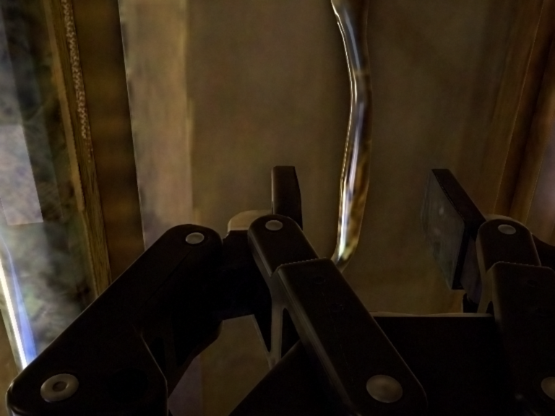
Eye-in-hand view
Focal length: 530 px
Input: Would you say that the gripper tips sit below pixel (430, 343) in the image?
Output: No
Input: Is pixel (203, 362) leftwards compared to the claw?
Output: Yes
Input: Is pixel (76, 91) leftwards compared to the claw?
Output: Yes
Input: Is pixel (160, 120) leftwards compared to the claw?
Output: Yes
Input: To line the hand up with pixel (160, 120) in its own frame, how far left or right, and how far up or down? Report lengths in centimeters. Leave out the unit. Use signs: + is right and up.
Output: [-6.5, 2.0]
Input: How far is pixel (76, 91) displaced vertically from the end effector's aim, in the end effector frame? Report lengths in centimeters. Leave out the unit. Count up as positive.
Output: 2.7
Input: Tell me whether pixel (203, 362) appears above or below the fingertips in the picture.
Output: Below
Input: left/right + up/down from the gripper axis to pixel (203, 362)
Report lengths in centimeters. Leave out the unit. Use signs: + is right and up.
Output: [-5.7, -8.4]
